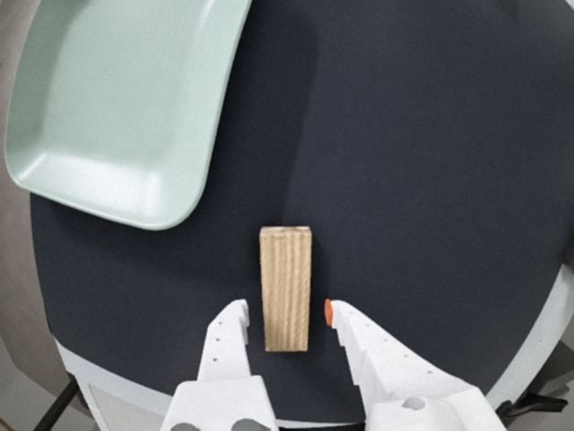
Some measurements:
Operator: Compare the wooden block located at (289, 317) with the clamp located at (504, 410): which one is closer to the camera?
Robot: the wooden block
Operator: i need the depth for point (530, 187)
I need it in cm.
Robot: 11 cm
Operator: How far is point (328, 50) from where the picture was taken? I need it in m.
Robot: 0.10 m
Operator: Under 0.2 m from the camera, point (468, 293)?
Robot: yes
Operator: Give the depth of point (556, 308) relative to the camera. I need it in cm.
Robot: 14 cm
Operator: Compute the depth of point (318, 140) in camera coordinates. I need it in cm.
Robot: 11 cm
